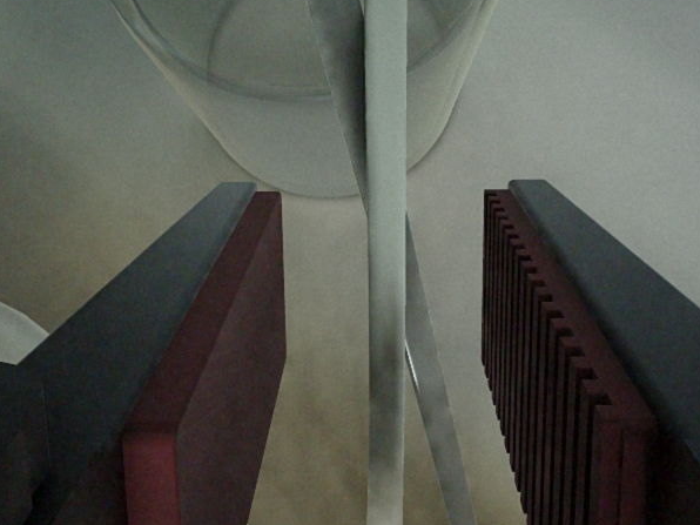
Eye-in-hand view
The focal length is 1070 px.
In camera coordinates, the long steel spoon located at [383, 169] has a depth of 16.9 centimetres.
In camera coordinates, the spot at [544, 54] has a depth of 29.5 centimetres.
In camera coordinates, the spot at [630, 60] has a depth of 29.4 centimetres.
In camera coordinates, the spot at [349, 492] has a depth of 28.0 centimetres.
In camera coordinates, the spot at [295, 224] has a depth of 29.0 centimetres.
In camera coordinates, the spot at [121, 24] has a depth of 29.9 centimetres.
